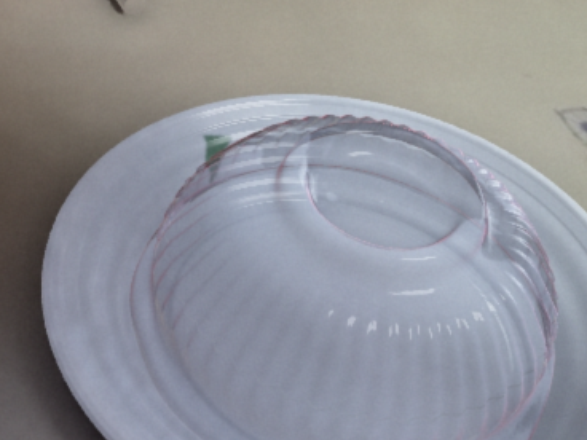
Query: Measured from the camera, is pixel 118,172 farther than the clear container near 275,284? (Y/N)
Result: Y
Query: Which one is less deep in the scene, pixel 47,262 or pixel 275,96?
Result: pixel 47,262
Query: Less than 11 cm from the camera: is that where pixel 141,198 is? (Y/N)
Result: N
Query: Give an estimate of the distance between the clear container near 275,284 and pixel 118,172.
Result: approximately 6.5 cm
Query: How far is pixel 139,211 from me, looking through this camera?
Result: approximately 26.3 cm
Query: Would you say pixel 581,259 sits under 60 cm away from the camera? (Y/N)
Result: Y
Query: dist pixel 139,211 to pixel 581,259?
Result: approximately 10.3 cm
